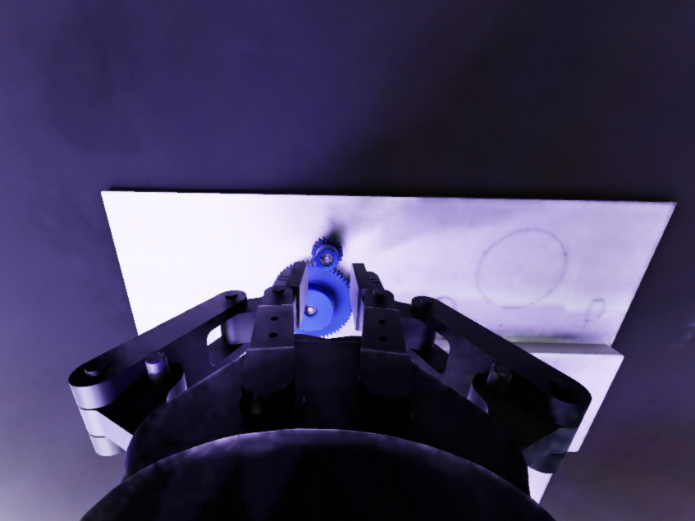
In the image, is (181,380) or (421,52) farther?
(421,52)

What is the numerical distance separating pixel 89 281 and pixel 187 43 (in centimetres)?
18.5

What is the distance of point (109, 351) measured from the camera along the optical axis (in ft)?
0.24

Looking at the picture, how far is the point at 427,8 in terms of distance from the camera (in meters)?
0.17

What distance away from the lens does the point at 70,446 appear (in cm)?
25.7

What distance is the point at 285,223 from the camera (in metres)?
0.19

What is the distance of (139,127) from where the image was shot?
17.1 centimetres

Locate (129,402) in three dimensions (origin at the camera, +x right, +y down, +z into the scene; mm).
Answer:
(-57, 37, 66)

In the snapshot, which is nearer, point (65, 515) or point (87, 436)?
point (87, 436)

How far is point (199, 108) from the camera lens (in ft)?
0.56

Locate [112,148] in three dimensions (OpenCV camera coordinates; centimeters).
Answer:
(-15.8, -7.4, 17.3)

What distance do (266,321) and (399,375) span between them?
43 millimetres

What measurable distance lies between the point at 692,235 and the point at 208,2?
0.35 meters

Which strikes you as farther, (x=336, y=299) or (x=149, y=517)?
(x=336, y=299)

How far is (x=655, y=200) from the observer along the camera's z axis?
212 mm

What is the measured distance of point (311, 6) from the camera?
0.524 feet

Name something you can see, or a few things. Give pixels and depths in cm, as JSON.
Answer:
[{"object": "small blue gear", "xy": [331, 247], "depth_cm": 18.3}]

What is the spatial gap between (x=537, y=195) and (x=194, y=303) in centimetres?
26.1
